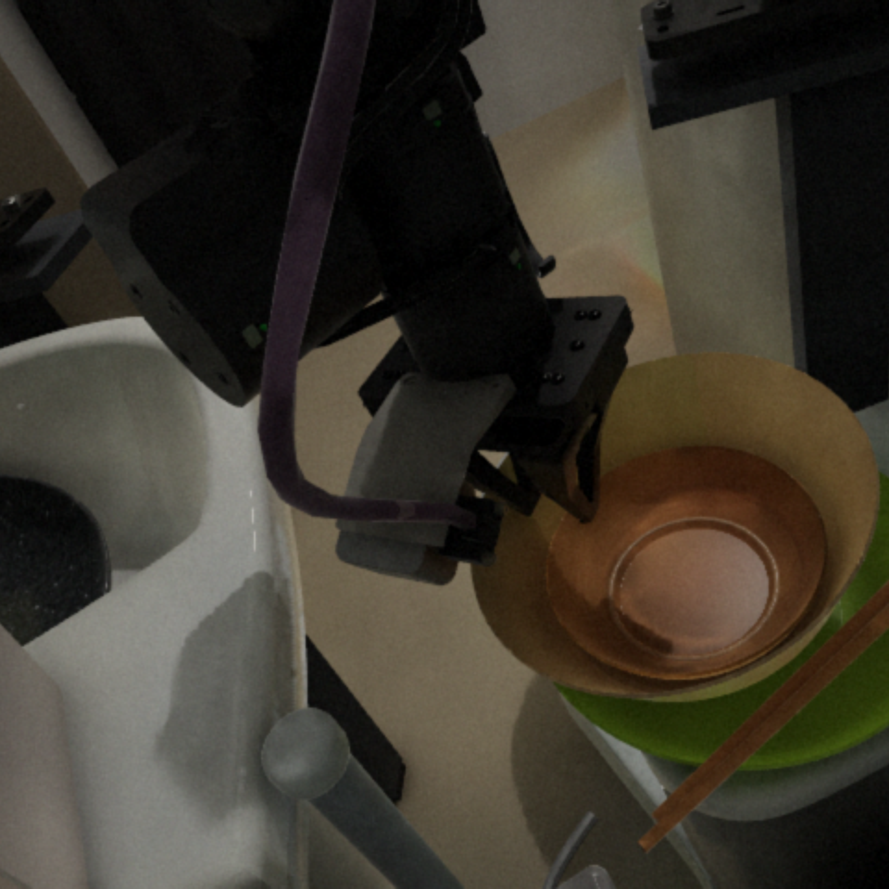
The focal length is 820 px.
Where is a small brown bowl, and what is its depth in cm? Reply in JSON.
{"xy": [651, 550], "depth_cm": 41.1}
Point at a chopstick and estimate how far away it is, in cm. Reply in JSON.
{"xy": [793, 704], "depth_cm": 32.3}
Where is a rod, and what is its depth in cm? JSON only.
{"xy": [362, 815], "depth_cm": 25.4}
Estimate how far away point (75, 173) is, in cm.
123.5
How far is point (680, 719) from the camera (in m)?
0.366
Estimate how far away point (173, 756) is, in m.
0.244
